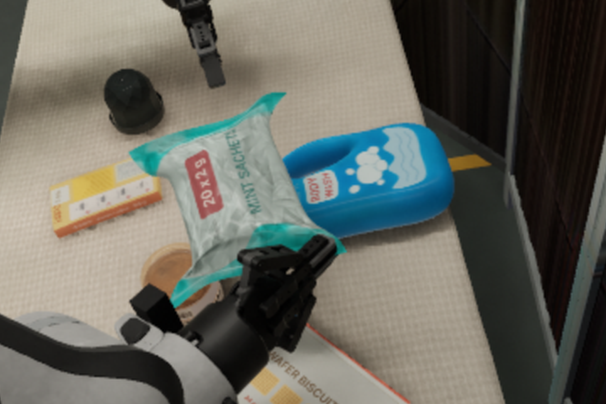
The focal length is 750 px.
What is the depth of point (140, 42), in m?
1.192
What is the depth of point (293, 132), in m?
1.020
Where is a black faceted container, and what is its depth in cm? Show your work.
Location: (130, 90)
Opposite edges: (117, 70), (143, 124)
Span in pixels = √((143 - 117)² + (124 - 70)²) = 60 px
Actual span ≈ 8.1 cm
Depth = focal length · actual span / span in pixels = 750 · 8.1 / 60 = 101.2 cm
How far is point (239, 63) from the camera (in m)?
1.120
